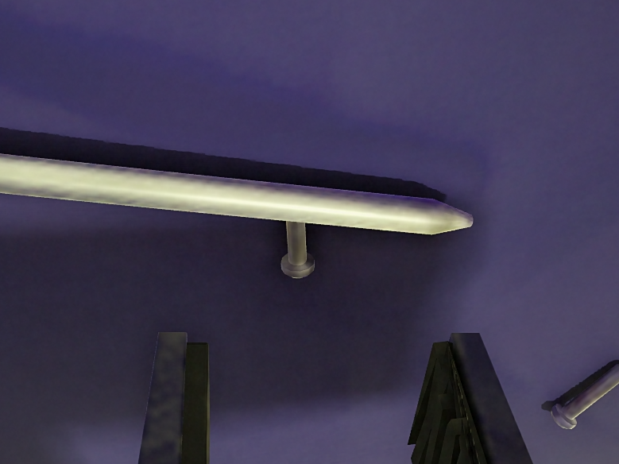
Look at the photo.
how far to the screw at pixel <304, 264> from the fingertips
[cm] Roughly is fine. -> Approx. 2 cm.
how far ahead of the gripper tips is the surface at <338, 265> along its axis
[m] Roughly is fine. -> Approx. 0.02 m.
